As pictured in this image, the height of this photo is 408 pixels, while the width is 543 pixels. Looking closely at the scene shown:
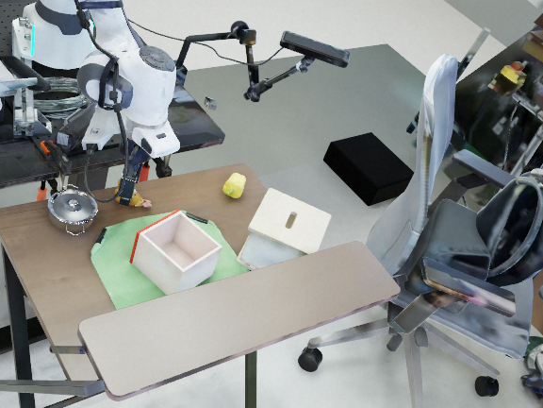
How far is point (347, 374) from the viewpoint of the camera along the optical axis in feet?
7.54

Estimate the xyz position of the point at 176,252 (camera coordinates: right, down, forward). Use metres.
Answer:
(-0.197, 0.101, 1.470)

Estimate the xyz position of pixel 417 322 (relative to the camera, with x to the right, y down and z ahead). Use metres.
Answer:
(0.393, 0.319, 1.908)

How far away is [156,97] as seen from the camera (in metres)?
1.32

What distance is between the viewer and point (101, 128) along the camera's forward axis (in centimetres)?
137.8

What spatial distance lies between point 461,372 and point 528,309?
17.40 inches

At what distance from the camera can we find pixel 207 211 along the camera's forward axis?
1.60 m

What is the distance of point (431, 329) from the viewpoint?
2.31 meters

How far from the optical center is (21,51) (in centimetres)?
165.0

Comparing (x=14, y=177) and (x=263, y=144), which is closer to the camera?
(x=14, y=177)

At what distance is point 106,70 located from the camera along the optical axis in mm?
1285

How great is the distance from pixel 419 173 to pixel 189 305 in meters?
0.78

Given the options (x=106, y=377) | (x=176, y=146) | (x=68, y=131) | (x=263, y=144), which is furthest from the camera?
(x=263, y=144)

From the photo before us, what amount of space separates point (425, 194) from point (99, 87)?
2.842 ft

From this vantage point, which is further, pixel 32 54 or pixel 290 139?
pixel 290 139

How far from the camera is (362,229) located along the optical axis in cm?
286.9

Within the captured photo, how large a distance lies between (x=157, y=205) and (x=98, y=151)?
181 millimetres
